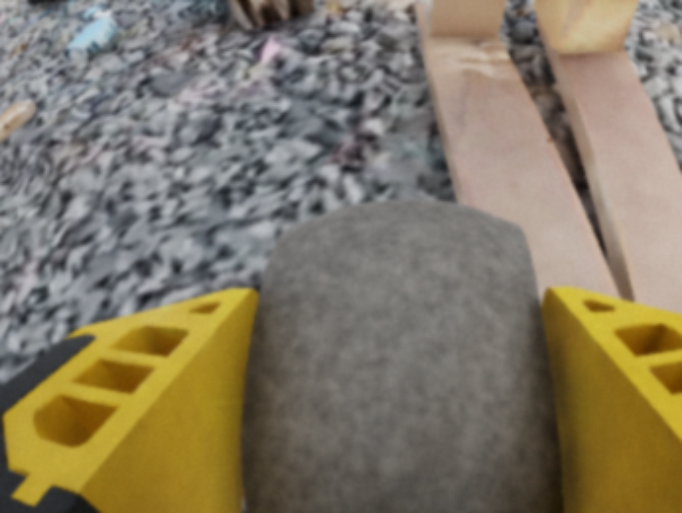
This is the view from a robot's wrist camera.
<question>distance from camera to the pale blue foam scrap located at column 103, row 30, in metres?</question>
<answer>0.342 m</answer>
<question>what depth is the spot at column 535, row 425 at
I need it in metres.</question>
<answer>0.078 m</answer>
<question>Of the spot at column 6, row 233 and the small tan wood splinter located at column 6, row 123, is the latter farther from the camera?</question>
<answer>yes</answer>
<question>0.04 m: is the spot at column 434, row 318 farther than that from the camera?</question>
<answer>yes</answer>
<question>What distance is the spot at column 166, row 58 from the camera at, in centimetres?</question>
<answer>31.9 cm</answer>
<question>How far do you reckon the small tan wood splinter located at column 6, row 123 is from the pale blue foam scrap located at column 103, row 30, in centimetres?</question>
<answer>11.8 cm</answer>
